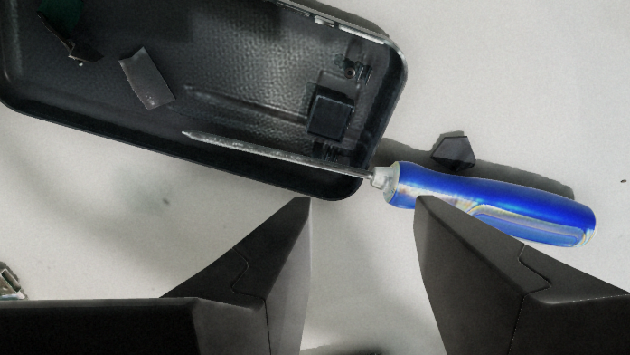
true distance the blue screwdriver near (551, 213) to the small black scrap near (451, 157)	0.046 meters
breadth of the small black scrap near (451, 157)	0.016 meters
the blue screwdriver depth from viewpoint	0.173 meters
